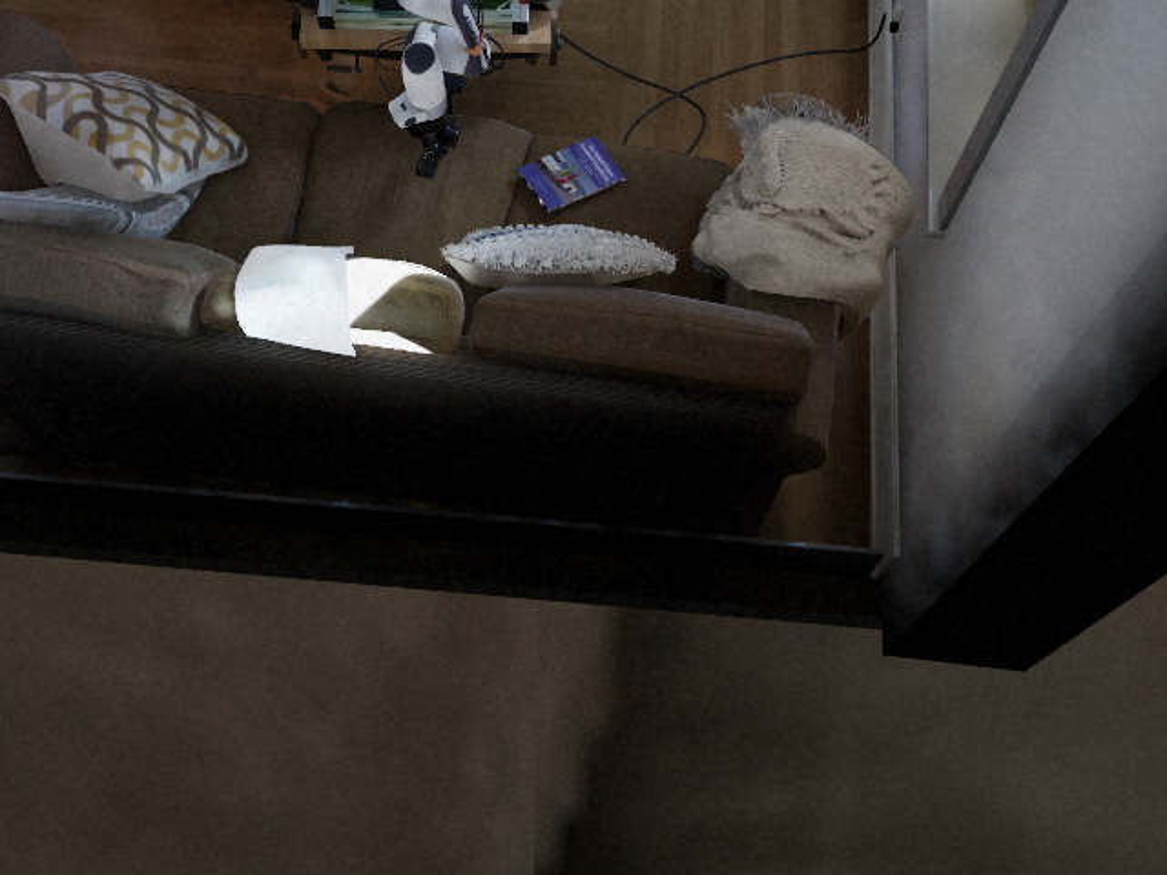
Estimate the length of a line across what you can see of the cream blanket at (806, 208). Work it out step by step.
True span ≈ 43.8 cm
Edge pixels: (729, 175), (895, 246)
Span in pixels = √((895 - 729)² + (246 - 175)²) = 181 px
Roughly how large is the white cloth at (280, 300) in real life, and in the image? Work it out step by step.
True span ≈ 22.9 cm
Edge pixels: (235, 300), (348, 300)
Span in pixels = 348 - 235 = 113 px
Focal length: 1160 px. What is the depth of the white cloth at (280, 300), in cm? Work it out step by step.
Distance from the camera = focal length × true span / span in pixels = 1160 × 22.9 / 113 = 235.1 cm
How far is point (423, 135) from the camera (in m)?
2.767
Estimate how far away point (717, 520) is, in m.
2.820
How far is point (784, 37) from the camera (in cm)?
384.8
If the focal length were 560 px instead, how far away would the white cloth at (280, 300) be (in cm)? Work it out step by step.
Distance from the camera = focal length × true span / span in pixels = 560 × 22.9 / 113 = 113.5 cm
